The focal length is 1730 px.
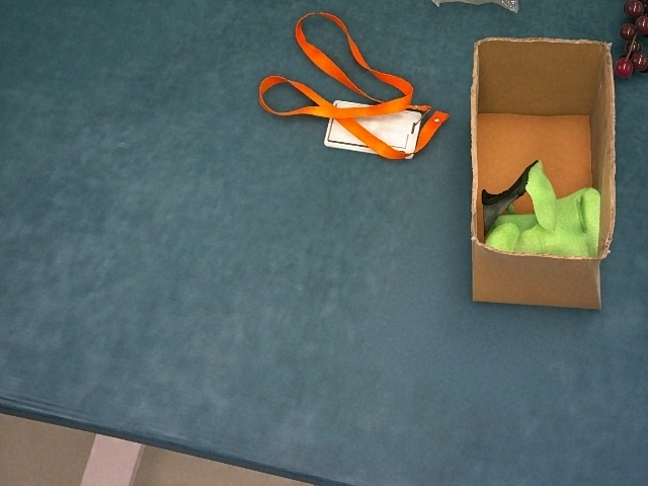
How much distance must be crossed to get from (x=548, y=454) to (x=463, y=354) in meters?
0.134

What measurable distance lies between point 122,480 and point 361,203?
82.1 cm

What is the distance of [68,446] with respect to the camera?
2.553 meters

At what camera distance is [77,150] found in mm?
1900

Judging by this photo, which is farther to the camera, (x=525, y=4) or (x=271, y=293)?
(x=525, y=4)

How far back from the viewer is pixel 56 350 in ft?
5.910

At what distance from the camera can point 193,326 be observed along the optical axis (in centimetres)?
180.1

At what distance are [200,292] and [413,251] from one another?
0.227 m

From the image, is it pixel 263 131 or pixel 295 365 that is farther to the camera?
pixel 263 131

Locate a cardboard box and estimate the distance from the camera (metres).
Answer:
[536, 78], 1.797 metres

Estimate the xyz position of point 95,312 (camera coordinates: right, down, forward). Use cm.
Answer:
(-23.9, 7.3, 181.6)

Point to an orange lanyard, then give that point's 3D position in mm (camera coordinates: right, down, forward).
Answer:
(383, 108), at (64, -145, 1873)

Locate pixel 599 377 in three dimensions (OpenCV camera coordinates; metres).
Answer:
(0.278, 0.135, 1.743)

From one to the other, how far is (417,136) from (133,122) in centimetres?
31.4

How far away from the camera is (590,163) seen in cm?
183.7

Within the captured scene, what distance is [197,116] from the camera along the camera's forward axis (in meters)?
1.906

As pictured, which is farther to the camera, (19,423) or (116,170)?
(19,423)

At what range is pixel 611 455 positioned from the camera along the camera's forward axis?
170.8 cm

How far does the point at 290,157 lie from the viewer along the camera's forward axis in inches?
73.86

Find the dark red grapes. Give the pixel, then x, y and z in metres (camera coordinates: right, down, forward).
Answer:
[635, 46], at (0.336, -0.212, 1.868)
